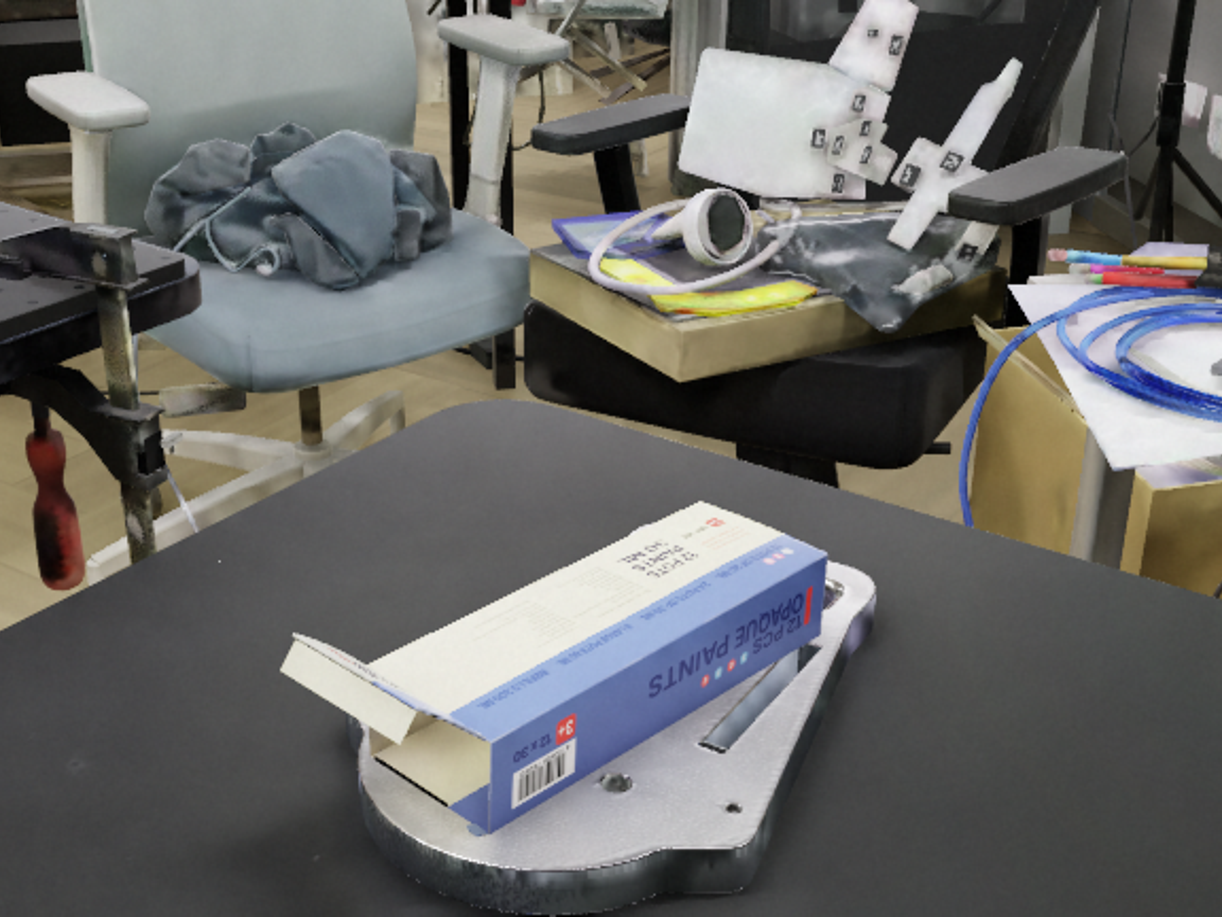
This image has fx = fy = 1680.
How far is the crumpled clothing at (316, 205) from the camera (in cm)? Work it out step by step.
Real span ≈ 37.9 cm
Edges: (159, 179), (453, 228)
Apparent span = √((453 − 159)² + (228 − 179)²) = 298 px
Depth = focal length × real span / apparent span = 1680 × 37.9 / 298 = 213.7 cm
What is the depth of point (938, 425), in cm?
188.2
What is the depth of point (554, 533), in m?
0.90
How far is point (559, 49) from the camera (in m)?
2.12
